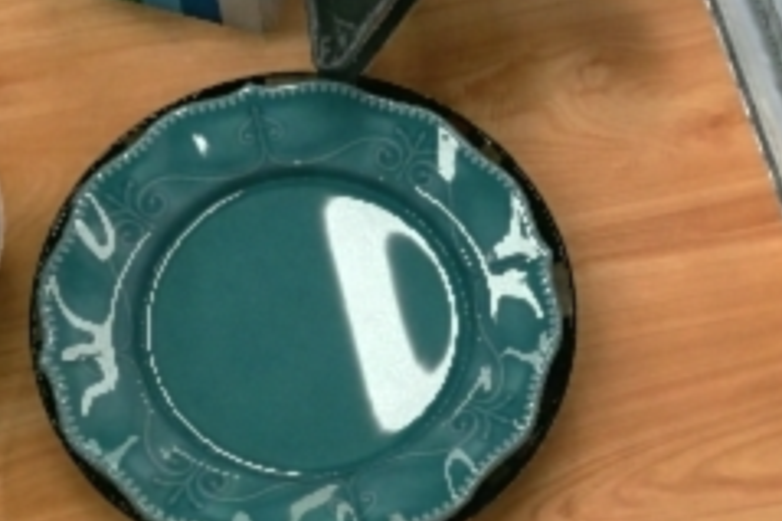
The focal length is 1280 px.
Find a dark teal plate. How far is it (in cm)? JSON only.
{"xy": [260, 244], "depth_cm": 54.2}
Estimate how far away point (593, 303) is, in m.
0.573
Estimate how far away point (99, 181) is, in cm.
52.5
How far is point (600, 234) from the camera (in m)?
0.583
